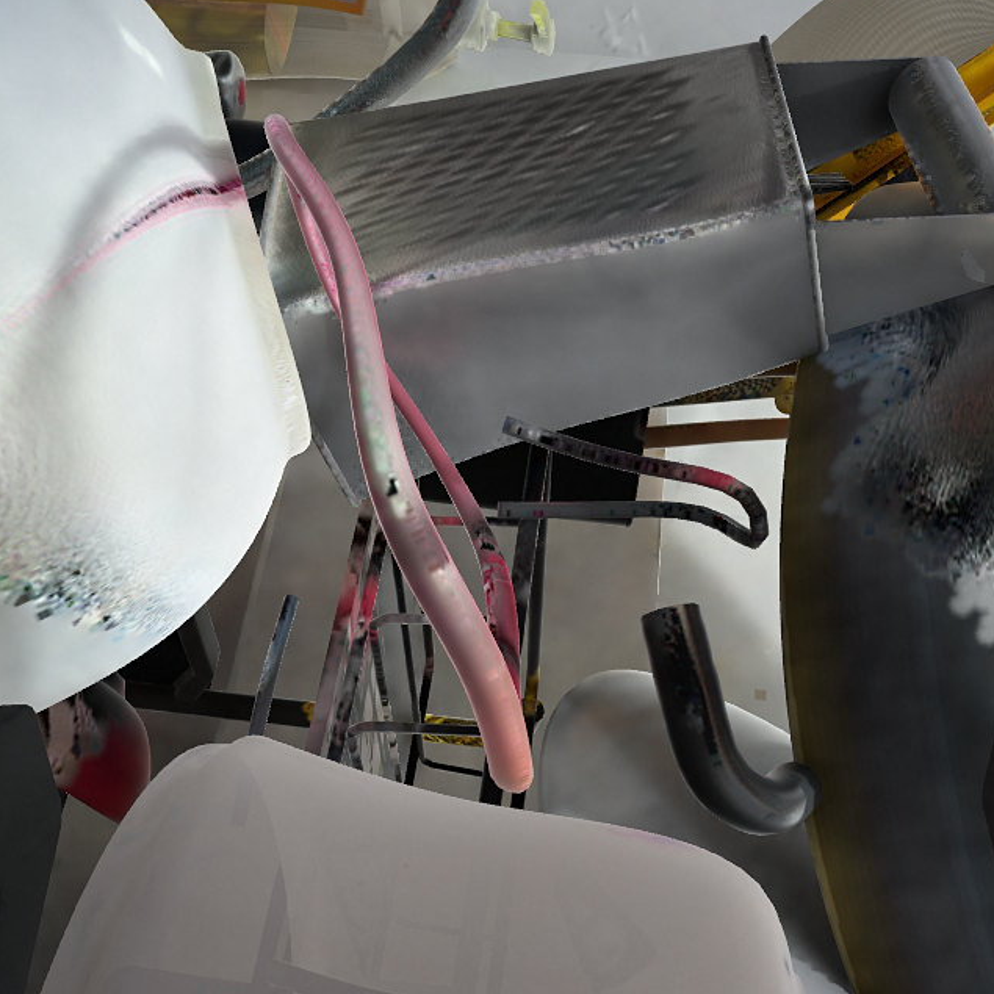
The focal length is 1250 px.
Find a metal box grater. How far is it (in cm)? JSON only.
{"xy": [653, 227], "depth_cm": 25.5}
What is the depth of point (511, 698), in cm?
17.4
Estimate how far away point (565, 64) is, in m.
0.83
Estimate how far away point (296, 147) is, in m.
0.17
